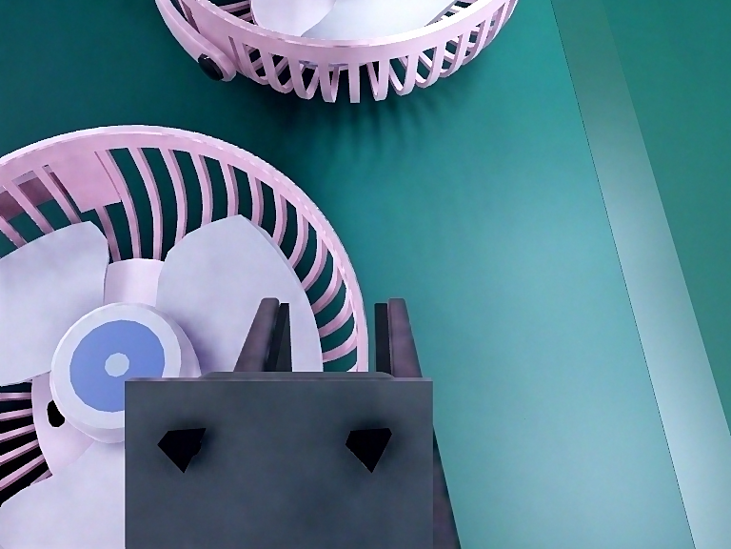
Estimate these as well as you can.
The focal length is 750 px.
A string stretched from the spot at (x=534, y=141) to the pink fan at (x=79, y=414) would measure 215mm.
The distance between the camera and the spot at (x=123, y=256) comes out to 311mm.
The camera sees the pink fan at (x=79, y=414) at a depth of 229mm.
Measured from the camera, the spot at (x=217, y=114) is 336mm away.
From the viewpoint, the spot at (x=534, y=141) is farther than the spot at (x=278, y=182) by approximately 88mm.
distance from the spot at (x=217, y=114) to the spot at (x=123, y=256) is roughly 77mm
